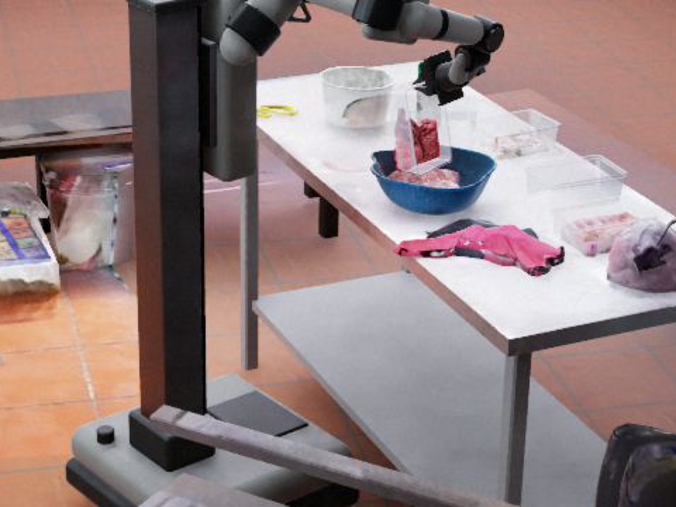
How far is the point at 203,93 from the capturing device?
3542 millimetres

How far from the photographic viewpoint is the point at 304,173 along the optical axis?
3.87 m

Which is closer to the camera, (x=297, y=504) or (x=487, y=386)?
(x=297, y=504)

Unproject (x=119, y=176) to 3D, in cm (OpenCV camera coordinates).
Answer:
(-63.0, -22.1, 505.5)

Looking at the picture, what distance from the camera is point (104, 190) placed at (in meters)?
5.05

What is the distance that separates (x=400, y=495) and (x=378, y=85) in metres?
1.71

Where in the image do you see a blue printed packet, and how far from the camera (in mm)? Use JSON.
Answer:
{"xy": [23, 247], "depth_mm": 4870}

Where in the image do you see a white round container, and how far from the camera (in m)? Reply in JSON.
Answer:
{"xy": [362, 104], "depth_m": 4.033}

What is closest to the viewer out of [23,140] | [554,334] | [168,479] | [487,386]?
[554,334]

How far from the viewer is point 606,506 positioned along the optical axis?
3050 mm

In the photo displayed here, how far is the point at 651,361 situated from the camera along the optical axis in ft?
15.42

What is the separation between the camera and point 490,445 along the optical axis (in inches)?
152.79

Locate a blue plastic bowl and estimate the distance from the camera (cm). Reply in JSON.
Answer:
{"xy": [472, 164], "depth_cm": 374.3}

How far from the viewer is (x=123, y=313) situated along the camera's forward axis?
490.4 centimetres

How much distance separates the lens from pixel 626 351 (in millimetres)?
4749

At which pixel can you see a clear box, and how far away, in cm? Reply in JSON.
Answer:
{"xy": [413, 102], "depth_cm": 371.0}

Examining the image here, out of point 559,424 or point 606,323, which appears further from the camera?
point 559,424

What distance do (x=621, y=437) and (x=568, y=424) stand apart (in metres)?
0.97

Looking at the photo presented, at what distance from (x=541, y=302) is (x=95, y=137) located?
6.818 feet

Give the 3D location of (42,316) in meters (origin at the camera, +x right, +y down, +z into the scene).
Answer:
(-0.818, 0.174, 4.878)

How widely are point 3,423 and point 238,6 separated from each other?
4.628 ft
